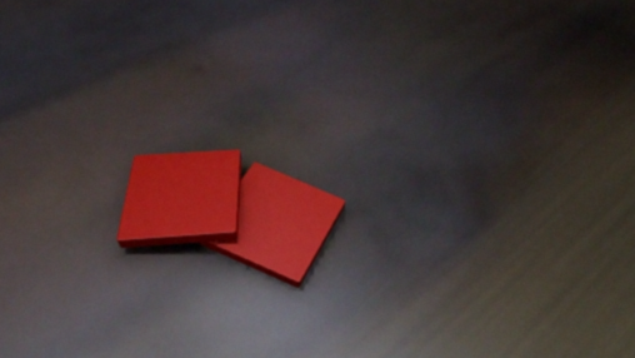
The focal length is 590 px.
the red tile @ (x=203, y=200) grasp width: 2.6 centimetres
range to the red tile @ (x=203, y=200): 13.9 centimetres
